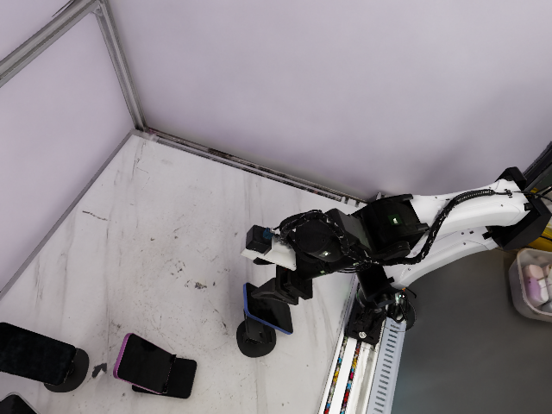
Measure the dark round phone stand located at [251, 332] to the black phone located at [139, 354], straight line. About 19.9 cm.
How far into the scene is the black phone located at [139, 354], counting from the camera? About 66.1 cm.
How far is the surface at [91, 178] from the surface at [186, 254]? About 35.6 cm.
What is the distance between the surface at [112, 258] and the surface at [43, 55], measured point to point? About 44.7 cm.
